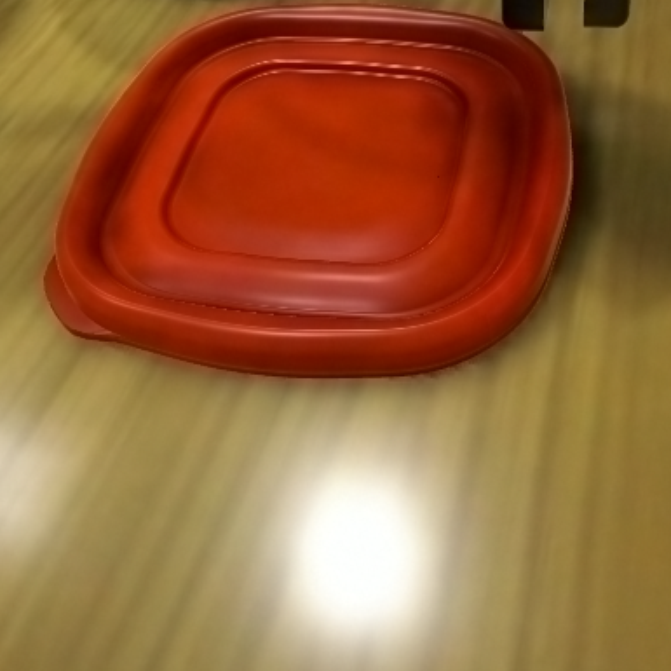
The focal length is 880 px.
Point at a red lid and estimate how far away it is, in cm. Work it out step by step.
Location: (297, 117)
Edges: (77, 167), (567, 211)
Span in the image = √((567 − 77)² + (211 − 167)²) = 492 px
Real span ≈ 11.3 cm
Distance from the camera = focal length × real span / span in the image = 880 × 11.3 / 492 = 20.2 cm
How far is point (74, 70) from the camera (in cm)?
25.0
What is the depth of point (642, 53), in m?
0.23
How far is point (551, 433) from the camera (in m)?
0.16
